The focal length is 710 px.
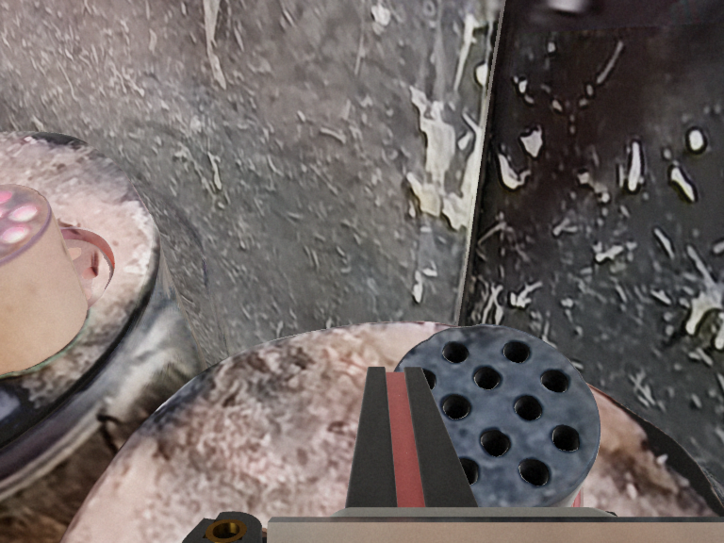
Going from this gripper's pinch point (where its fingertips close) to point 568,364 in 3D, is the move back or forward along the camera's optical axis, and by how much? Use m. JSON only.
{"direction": "forward", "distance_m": 0.165}

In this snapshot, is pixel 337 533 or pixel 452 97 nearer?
pixel 337 533

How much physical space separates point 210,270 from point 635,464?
0.580 m

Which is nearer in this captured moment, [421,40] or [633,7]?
[633,7]

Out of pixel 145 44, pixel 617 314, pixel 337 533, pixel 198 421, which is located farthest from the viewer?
pixel 145 44

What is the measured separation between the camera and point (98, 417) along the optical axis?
1.643 feet

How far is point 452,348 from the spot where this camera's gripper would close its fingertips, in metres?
0.181

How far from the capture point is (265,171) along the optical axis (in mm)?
671

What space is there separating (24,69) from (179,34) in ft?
1.141

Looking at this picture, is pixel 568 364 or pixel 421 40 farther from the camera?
pixel 421 40

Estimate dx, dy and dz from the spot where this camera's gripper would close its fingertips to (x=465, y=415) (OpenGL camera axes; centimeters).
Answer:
(4.2, -3.3, -16.0)

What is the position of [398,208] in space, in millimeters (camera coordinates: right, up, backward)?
(30, 51, -582)

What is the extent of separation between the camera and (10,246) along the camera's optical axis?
422mm

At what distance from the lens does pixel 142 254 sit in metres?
0.543

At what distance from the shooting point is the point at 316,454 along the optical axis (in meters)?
0.420

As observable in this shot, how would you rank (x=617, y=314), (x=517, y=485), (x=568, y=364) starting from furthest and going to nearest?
(x=617, y=314), (x=568, y=364), (x=517, y=485)

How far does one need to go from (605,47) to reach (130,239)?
1.206 feet

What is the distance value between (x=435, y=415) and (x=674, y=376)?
1.323ft

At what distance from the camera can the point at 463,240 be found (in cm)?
55.6

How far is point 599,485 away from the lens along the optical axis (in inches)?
15.86

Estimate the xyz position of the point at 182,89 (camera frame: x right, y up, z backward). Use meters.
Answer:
(-0.173, 0.176, -0.682)

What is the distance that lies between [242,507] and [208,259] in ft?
1.555

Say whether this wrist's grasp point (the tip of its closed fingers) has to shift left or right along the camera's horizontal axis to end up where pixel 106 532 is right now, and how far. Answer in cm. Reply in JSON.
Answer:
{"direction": "left", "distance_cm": 15.1}

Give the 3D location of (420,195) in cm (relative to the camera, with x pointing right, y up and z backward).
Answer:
(4.6, 6.0, -55.6)

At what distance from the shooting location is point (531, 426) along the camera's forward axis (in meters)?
0.325

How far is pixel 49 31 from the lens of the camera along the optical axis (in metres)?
0.783

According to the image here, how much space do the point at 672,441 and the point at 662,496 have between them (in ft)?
0.099
